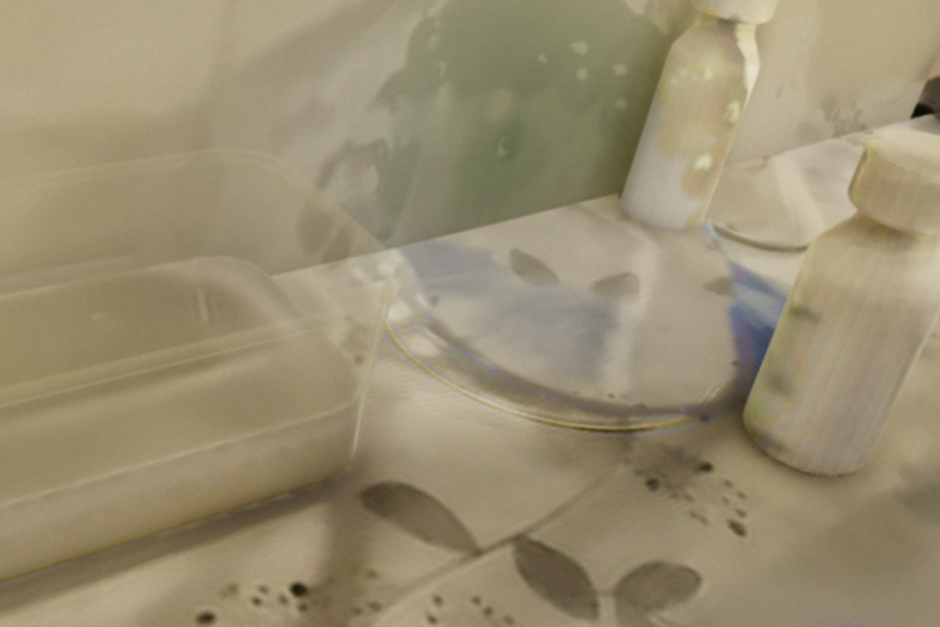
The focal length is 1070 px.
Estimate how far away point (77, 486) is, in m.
0.257
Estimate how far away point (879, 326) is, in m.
0.297
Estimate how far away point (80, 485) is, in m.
0.257
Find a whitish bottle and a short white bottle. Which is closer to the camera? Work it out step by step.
Whitish bottle: at (679, 148), depth ≈ 43.4 cm
Short white bottle: at (842, 366), depth ≈ 30.7 cm
Compare the depths: 30.7 < 43.4
Closer: short white bottle
